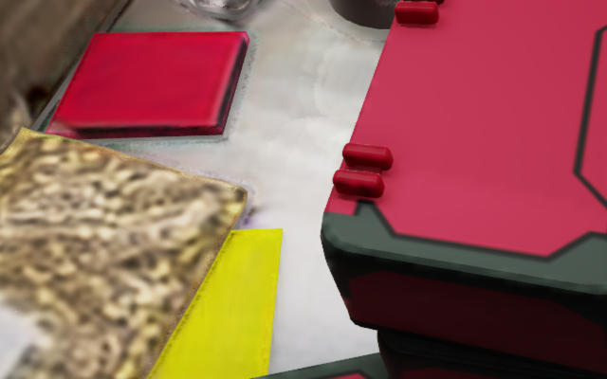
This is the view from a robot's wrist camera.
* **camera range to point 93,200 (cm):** 35
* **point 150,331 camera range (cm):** 30
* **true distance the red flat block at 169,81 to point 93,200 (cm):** 9
